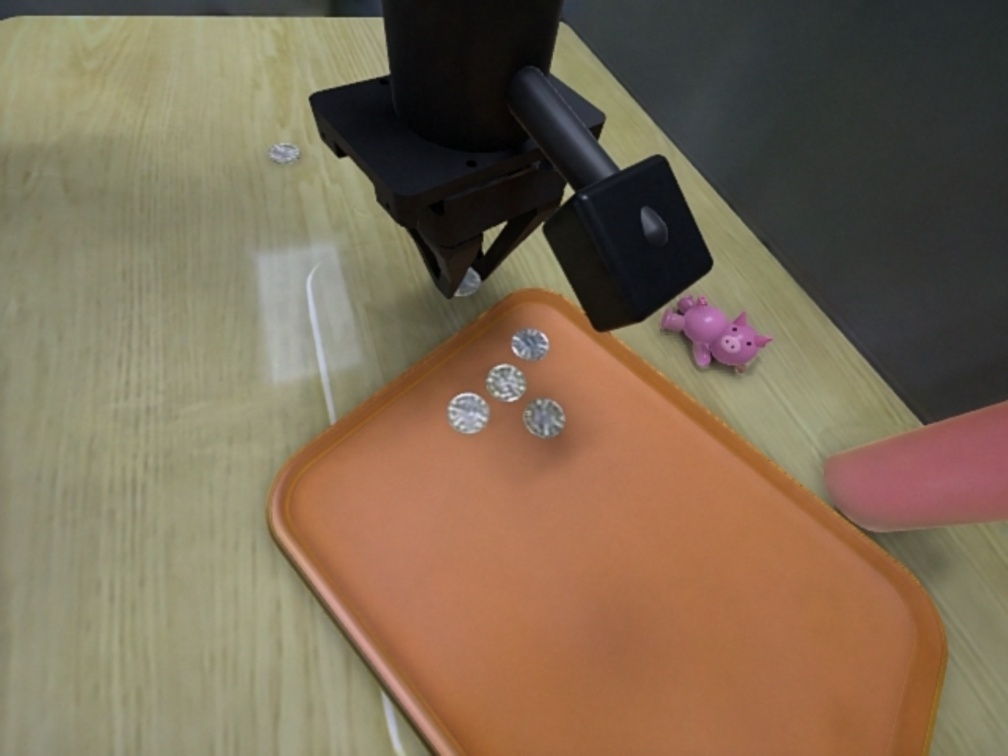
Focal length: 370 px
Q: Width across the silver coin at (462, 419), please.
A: Around 0.025 m
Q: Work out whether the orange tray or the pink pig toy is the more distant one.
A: The pink pig toy
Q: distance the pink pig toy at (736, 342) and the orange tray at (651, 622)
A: Around 0.173 m
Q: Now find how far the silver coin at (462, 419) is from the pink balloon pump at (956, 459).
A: Around 0.236 m
